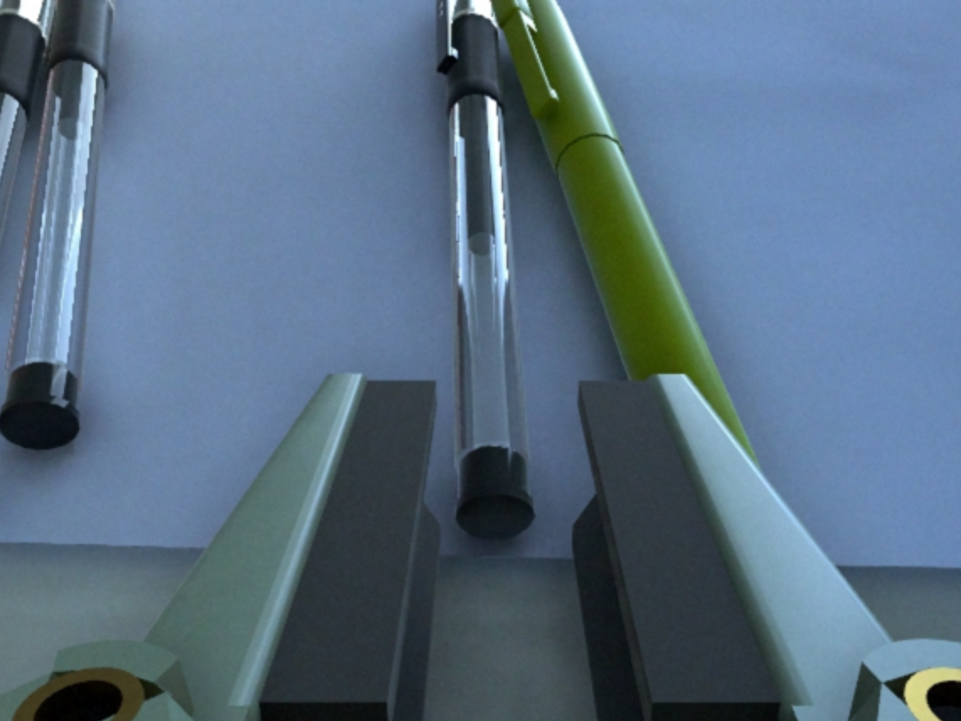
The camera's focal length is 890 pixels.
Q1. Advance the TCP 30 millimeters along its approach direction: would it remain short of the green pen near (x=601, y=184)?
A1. Yep.

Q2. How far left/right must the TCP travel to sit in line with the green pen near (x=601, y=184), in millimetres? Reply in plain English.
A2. 16 millimeters to the right, roughly.

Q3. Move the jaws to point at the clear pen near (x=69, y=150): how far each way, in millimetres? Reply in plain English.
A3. Translate 73 millimeters to the left and 26 millimeters up.

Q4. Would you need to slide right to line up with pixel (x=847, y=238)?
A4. Yep.

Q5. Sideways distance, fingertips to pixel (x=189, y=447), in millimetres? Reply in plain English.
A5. I'd say 42 millimeters to the left.

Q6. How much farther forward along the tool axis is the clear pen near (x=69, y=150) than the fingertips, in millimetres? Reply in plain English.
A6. It's 66 millimeters.

